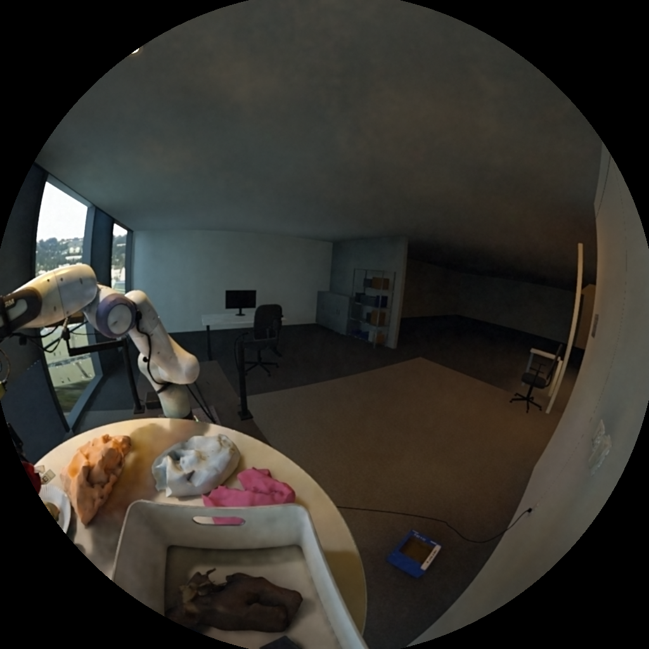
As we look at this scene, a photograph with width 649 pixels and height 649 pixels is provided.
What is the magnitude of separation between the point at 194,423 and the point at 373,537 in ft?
4.564

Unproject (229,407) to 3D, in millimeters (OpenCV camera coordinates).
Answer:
(-499, 436, 1077)

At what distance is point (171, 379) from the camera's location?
2.029 feet

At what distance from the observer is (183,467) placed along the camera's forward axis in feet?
1.298

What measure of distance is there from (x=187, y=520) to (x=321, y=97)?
1693 mm

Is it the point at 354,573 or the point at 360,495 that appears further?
the point at 360,495

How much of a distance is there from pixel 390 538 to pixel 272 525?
4.690 feet

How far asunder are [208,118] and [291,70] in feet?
2.233

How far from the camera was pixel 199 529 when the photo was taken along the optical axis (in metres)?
0.236

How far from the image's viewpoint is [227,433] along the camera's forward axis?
2.056 feet

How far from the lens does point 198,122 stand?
3.036ft

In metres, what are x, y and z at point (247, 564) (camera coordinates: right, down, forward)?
(-0.142, 0.442, 0.238)

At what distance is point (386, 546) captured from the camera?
95.9 centimetres

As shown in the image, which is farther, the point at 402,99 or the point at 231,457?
the point at 402,99

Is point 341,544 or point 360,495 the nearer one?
point 341,544

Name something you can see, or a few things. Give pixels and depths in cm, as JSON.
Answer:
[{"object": "blue carton", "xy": [426, 550], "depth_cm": 86.9}, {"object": "peach orange clothing", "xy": [112, 450], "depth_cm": 34.6}, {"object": "crumpled pale cloth", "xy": [206, 466], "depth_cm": 42.4}]

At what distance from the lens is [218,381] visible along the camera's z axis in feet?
4.378

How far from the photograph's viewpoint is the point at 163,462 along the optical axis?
0.376 m
